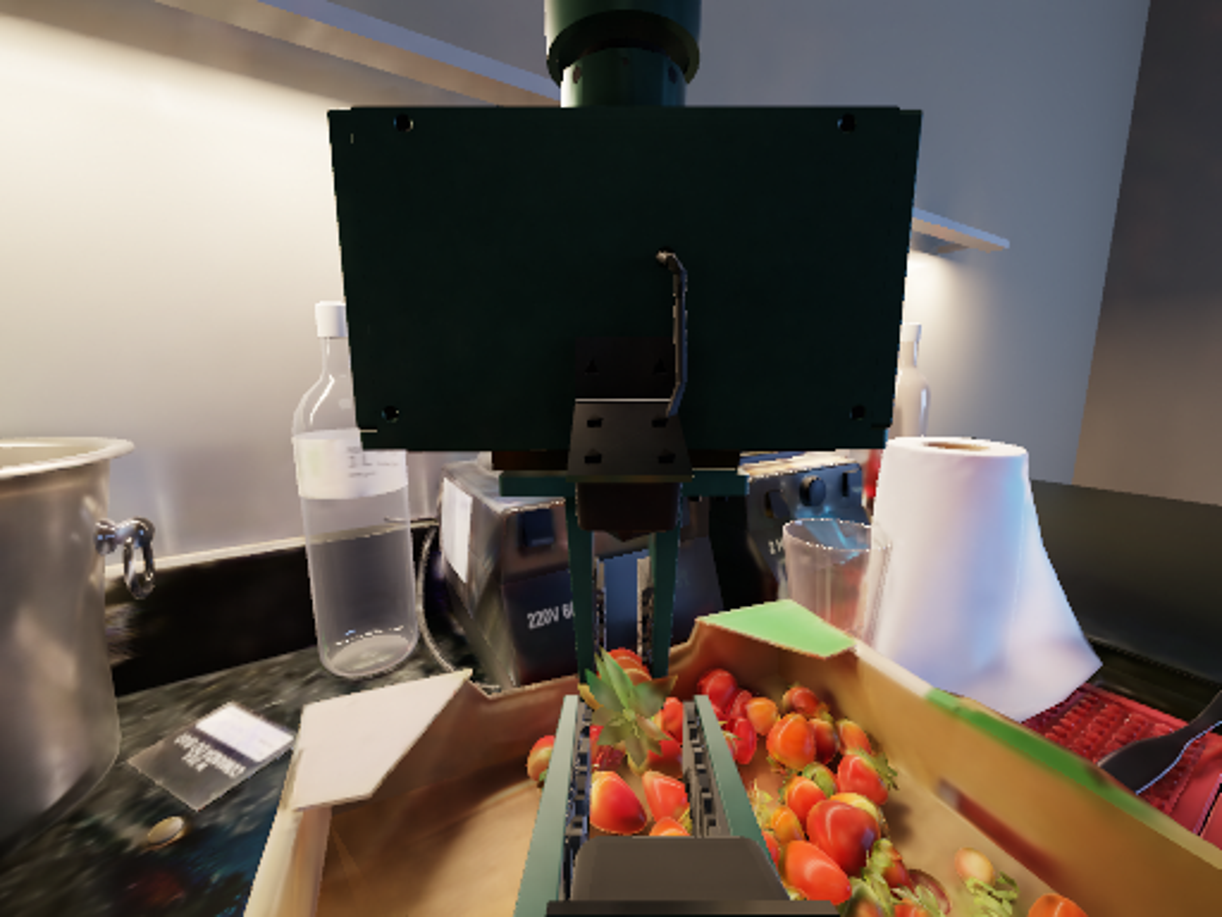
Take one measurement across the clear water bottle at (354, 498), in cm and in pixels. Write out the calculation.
True size ≈ 28.1 cm
Edge pixels: (336, 336), (374, 673)
Size in pixels = √((374 − 336)² + (673 − 336)²) = 339 px
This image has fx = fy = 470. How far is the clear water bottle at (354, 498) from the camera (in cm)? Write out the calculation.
Depth = focal length × true size ÷ size in pixels = 470 × 28.1 ÷ 339 = 39.0 cm
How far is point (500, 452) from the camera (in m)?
0.14
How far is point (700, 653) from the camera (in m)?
0.35
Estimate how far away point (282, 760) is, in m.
0.32
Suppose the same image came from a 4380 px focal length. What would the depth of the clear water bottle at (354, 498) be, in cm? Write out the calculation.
Depth = focal length × true size ÷ size in pixels = 4380 × 28.1 ÷ 339 = 363.1 cm
